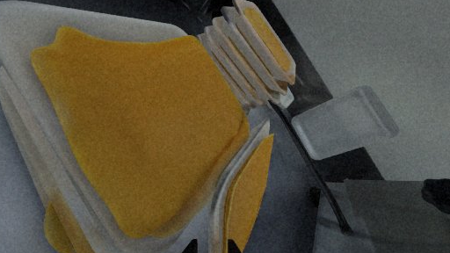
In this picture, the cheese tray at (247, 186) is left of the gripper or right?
Right

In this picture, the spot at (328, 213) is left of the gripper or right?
Right

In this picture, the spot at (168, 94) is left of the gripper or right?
Left

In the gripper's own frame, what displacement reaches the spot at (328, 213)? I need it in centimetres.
19.1 centimetres right, 9.4 centimetres down, 17.8 centimetres forward

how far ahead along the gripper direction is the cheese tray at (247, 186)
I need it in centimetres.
Approximately 7.6 centimetres

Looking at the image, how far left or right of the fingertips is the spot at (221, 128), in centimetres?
0.7 centimetres right

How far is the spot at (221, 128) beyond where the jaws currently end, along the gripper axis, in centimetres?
Approximately 4.0 centimetres

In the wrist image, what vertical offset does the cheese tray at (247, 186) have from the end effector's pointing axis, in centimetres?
0.1 centimetres up

